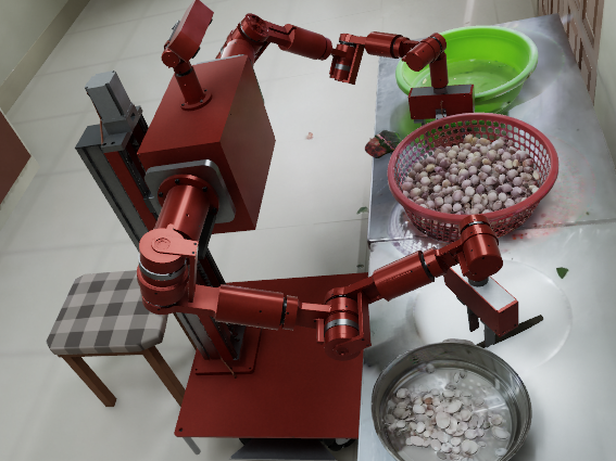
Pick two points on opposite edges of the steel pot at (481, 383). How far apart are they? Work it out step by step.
Real span ~ 28.2 cm
Edges: (382, 444), (519, 376)
Span in the image = sqrt((519 - 382)**2 + (444 - 376)**2) = 153 px
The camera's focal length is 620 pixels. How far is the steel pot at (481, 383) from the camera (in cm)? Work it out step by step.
Distance = focal length * real span / span in the image = 620 * 28.2 / 153 = 114.3 cm
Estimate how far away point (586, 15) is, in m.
2.071
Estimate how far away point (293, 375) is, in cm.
176.5
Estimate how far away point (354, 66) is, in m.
1.681
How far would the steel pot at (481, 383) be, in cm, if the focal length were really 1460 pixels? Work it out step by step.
Distance = focal length * real span / span in the image = 1460 * 28.2 / 153 = 269.1 cm
